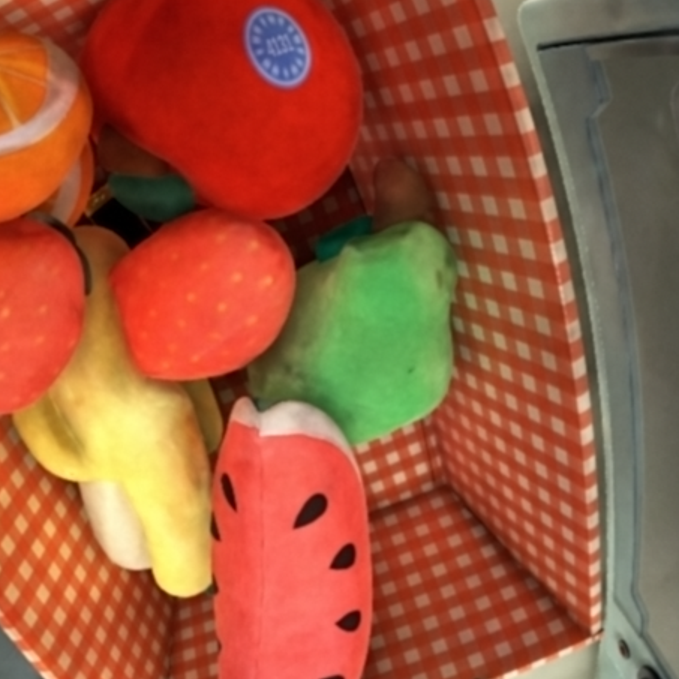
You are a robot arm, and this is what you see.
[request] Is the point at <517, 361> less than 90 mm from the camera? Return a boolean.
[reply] False
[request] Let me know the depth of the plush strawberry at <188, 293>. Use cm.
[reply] About 15.9 cm
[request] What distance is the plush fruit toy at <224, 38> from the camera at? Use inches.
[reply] About 5.1 in
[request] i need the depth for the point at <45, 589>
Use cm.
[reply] About 17.7 cm
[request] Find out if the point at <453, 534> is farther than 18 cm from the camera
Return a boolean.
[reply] True
